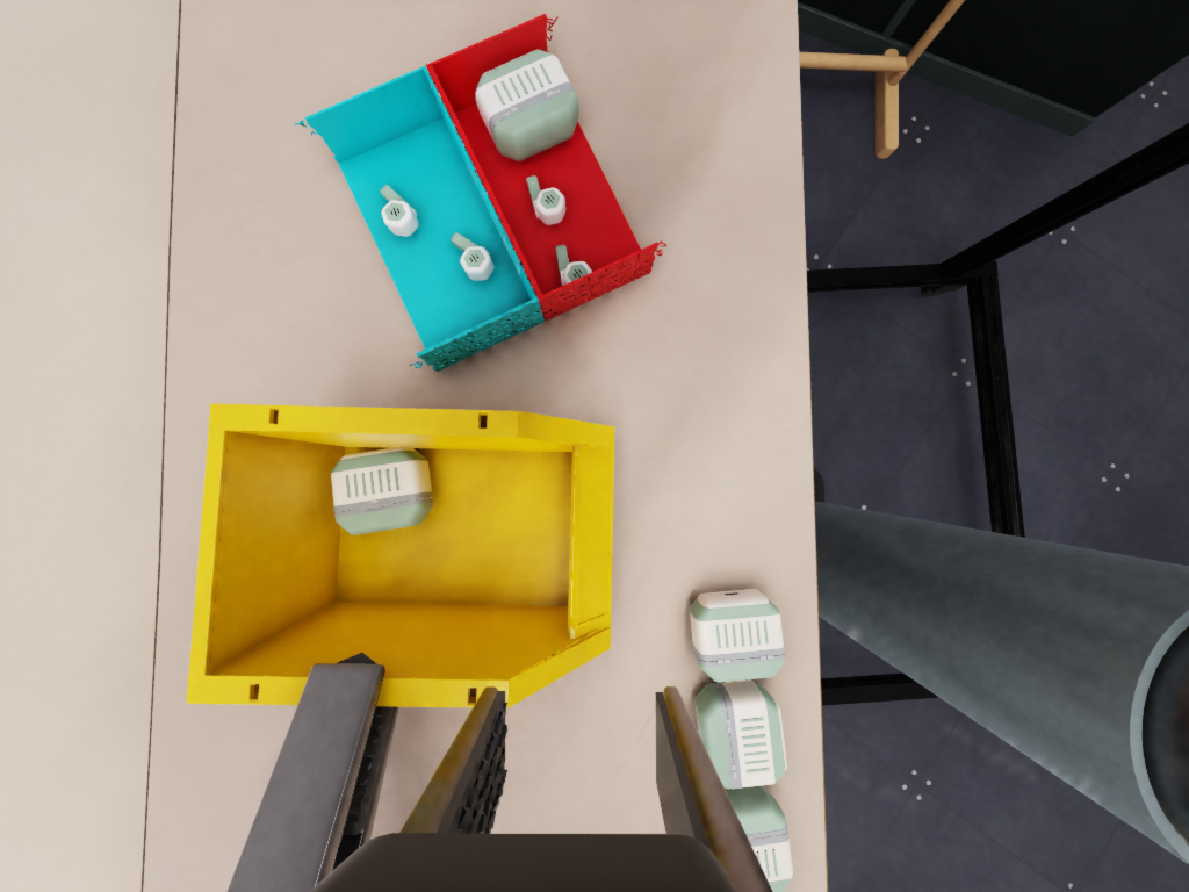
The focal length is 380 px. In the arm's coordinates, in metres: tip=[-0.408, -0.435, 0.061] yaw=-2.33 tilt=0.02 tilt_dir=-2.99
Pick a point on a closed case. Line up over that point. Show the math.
Closed case: pixel (743, 646)
Where the gripper would land: (584, 617)
Offset right in the picture ≈ 0.084 m
Offset up in the picture ≈ -0.022 m
Picture right, in the arm's axes = (cos(yaw), sin(yaw)) = (cos(-2.33), sin(-2.33)) = (-0.688, -0.725)
Picture up, in the arm's axes = (-sin(yaw), cos(yaw)) = (0.725, -0.688)
Move = offset right × picture right + offset up × picture up = 0.084 × (-0.688, -0.725) + (-0.022) × (0.725, -0.688) = (-0.074, -0.046) m
Target = tip + move = (-0.408, -0.435) + (-0.074, -0.046) = (-0.482, -0.481) m
Length of the move = √((-0.074)² + (-0.046)²) = 0.087 m
Lined up to begin with (within 0.02 m)? 0.087 ≥ 0.02, so no
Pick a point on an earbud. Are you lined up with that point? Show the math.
Earbud: pixel (476, 257)
Where the gripper would land: (584, 617)
Offset right in the picture ≈ -0.062 m
Offset up in the picture ≈ 0.192 m
Picture right, in the arm's axes = (cos(yaw), sin(yaw)) = (cos(-2.33), sin(-2.33)) = (-0.688, -0.725)
Picture up, in the arm's axes = (-sin(yaw), cos(yaw)) = (0.725, -0.688)
Move = offset right × picture right + offset up × picture up = -0.062 × (-0.688, -0.725) + 0.192 × (0.725, -0.688) = (0.182, -0.087) m
Target = tip + move = (-0.408, -0.435) + (0.182, -0.087) = (-0.226, -0.522) m
Length of the move = √(0.182² + (-0.087)²) = 0.202 m
Lined up (within 0.02 m)? 0.202 ≥ 0.02, so no
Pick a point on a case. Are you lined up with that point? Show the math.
Case: pixel (513, 99)
Where the gripper would land: (584, 617)
Offset right in the picture ≈ -0.040 m
Offset up in the picture ≈ 0.278 m
Picture right, in the arm's axes = (cos(yaw), sin(yaw)) = (cos(-2.33), sin(-2.33)) = (-0.688, -0.725)
Picture up, in the arm's axes = (-sin(yaw), cos(yaw)) = (0.725, -0.688)
Move = offset right × picture right + offset up × picture up = -0.040 × (-0.688, -0.725) + 0.278 × (0.725, -0.688) = (0.229, -0.162) m
Target = tip + move = (-0.408, -0.435) + (0.229, -0.162) = (-0.179, -0.597) m
Length of the move = √(0.229² + (-0.162)²) = 0.281 m
Lined up (within 0.02 m)? 0.281 ≥ 0.02, so no
